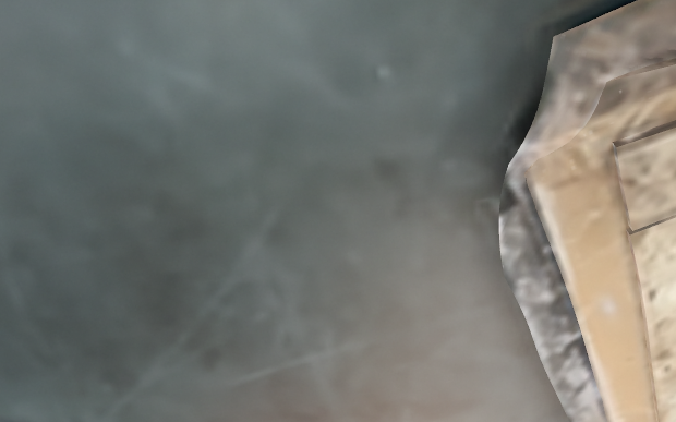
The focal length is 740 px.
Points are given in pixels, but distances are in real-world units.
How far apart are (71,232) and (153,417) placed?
2.47 inches

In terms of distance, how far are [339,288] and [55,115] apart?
0.076 metres

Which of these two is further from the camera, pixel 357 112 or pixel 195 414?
pixel 195 414

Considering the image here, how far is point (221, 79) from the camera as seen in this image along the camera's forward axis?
149mm

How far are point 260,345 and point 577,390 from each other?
81 millimetres

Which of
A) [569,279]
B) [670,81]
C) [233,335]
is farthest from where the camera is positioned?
[233,335]

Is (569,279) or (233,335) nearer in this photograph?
(569,279)

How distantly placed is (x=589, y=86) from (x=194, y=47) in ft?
0.250

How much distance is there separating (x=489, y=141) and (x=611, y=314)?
51 millimetres

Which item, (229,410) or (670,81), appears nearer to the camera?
(670,81)

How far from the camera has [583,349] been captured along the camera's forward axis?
0.587 feet

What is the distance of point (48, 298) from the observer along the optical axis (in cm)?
17.8

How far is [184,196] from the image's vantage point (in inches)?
6.45

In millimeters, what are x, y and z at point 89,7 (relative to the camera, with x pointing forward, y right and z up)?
(140, -47, 39)

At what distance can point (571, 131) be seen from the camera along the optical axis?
143mm

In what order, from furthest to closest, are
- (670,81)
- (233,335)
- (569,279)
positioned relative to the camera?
1. (233,335)
2. (569,279)
3. (670,81)

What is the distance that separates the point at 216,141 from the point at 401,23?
1.81 inches

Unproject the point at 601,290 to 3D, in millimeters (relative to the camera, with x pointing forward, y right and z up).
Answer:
(165, 59, -18)

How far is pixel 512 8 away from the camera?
14.3 centimetres

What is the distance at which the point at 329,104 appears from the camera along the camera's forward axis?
0.153 metres

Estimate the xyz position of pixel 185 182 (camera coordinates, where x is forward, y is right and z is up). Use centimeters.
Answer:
(16.2, -3.4, 0.6)

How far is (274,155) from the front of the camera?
0.522 ft

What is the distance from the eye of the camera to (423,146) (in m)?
0.159
